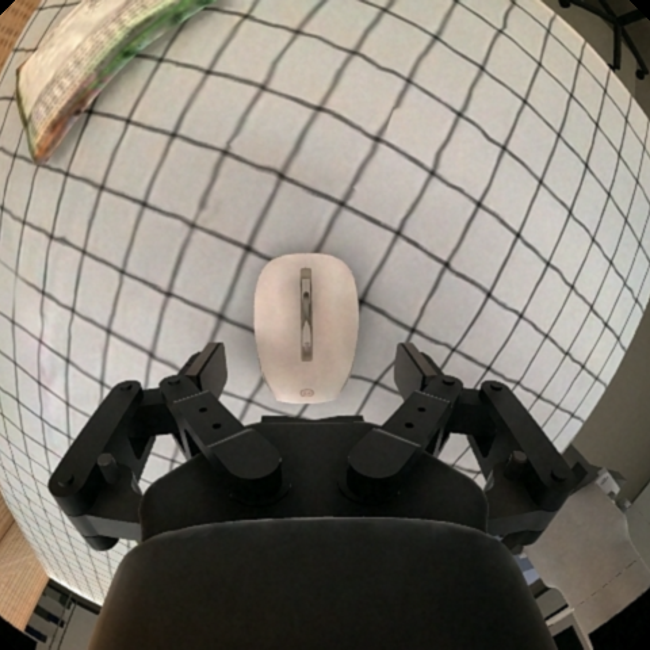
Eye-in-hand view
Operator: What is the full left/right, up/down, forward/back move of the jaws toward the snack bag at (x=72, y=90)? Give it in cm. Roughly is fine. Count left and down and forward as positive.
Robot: (+15, -17, +1)
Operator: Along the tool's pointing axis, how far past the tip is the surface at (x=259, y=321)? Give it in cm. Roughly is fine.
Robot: 2
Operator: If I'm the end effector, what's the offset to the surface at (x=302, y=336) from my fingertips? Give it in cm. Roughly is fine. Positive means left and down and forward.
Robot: (+0, -1, +1)
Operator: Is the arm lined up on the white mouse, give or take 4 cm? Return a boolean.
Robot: True
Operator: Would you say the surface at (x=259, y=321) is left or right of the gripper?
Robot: left
